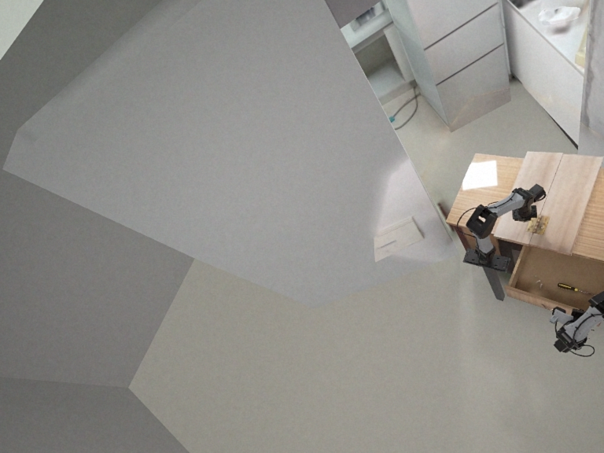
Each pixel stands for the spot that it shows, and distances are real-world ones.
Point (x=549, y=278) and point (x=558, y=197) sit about 0.42 metres from each other.
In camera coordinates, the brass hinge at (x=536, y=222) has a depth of 1.83 metres.
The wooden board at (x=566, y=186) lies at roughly 1.84 metres from the camera.
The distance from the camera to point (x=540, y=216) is 1.83 metres.
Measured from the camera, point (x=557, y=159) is 1.91 metres away.
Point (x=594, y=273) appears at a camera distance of 1.80 metres.
